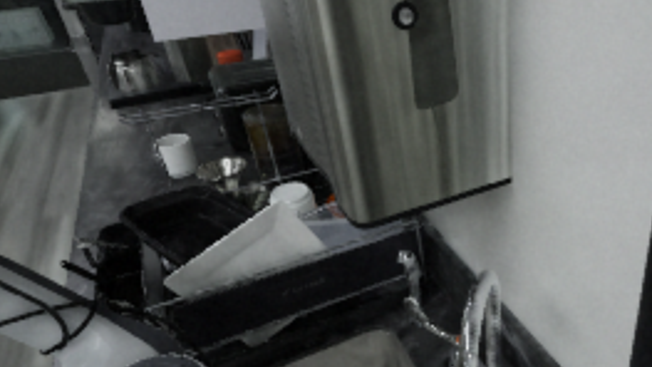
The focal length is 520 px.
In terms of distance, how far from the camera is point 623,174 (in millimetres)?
404

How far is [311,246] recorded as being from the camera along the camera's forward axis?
2.758ft

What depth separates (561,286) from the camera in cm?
55.8

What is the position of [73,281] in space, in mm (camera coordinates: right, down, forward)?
(-431, 190, 1219)

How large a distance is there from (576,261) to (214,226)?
2.170 ft

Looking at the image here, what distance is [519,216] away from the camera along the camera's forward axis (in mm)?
616

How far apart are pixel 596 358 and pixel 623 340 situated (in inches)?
2.76

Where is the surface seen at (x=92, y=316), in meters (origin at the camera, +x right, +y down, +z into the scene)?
(-0.197, 0.127, 0.597)

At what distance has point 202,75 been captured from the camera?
2157 mm

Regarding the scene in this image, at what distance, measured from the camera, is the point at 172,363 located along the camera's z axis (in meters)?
0.51

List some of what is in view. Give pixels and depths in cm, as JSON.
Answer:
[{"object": "white rectangular dish", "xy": [281, 226], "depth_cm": 81.9}]

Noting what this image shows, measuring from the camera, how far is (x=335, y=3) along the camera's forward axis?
0.48 meters

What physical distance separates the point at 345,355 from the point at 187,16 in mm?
578

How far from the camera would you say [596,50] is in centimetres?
40.1
